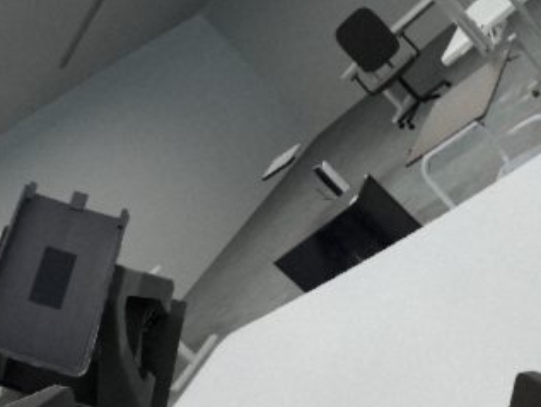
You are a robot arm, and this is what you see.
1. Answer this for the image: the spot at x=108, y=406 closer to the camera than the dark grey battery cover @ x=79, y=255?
No.
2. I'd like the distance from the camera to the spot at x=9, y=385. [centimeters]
24.7 centimeters.
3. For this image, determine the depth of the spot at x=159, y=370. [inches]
10.7 inches.
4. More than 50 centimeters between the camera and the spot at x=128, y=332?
No.
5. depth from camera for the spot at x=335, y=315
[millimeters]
666 millimeters.
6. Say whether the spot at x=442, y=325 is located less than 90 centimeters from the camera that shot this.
Yes.
